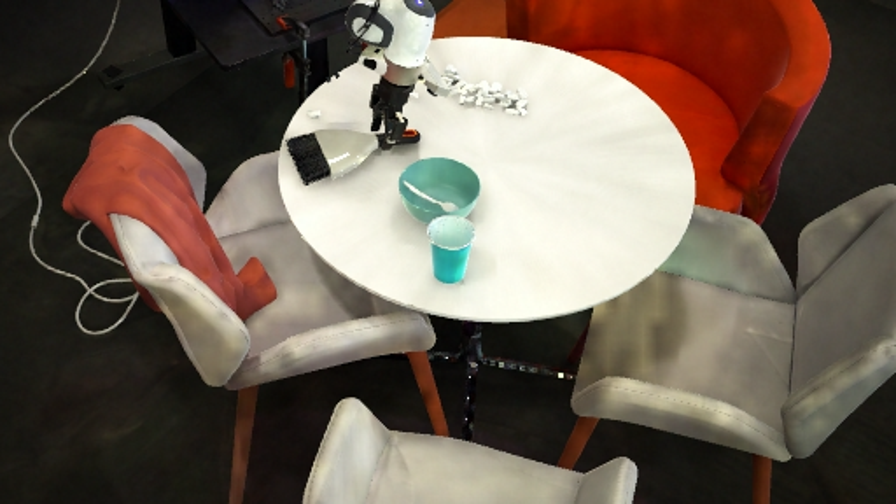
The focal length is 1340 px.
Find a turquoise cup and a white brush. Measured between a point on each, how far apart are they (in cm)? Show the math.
Turquoise cup: at (448, 270), depth: about 265.6 cm
White brush: at (338, 149), depth: about 290.9 cm
Offset in the image plane: about 35.1 cm
Depth offset = 290.9 - 265.6 = 25.3 cm
Straight-line distance = sqrt(offset in the image plane^2 + depth offset^2) = sqrt(35.1^2 + 25.3^2) = 43.3 cm
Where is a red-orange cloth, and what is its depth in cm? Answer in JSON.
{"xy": [139, 177], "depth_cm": 265.4}
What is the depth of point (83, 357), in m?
3.469
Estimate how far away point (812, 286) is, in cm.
304.1
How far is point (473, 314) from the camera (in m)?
2.637
